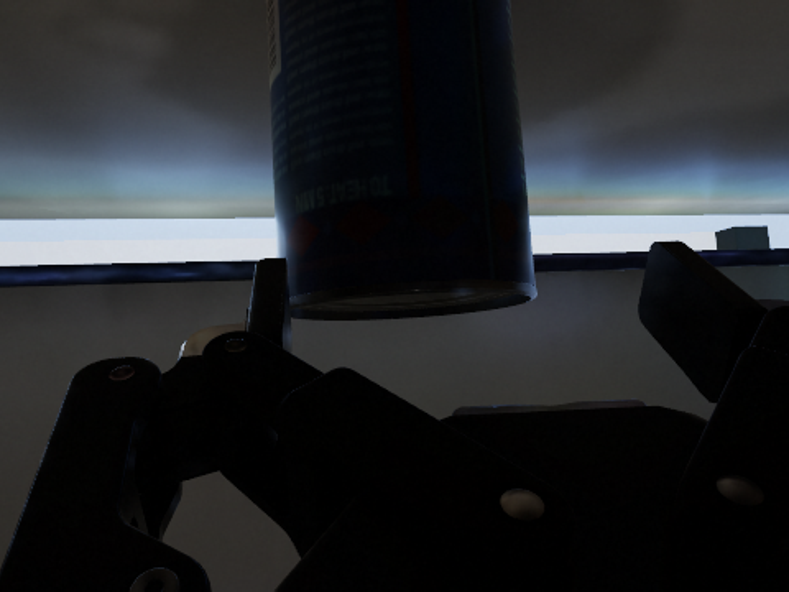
Operator: With respect to the gripper, is the spot at (64, 278) located on the left or on the right?
Robot: Left.
Operator: How far forward until the jaws are level with the spot at (431, 395)?
Robot: 28.2 centimeters.
Operator: Forward distance along the gripper's axis, fingertips to the spot at (64, 278)?
Robot: 29.4 centimeters.
Operator: In the robot's wrist image, does the tool tip move up or down to aim at the spot at (431, 395)?
Robot: Down.
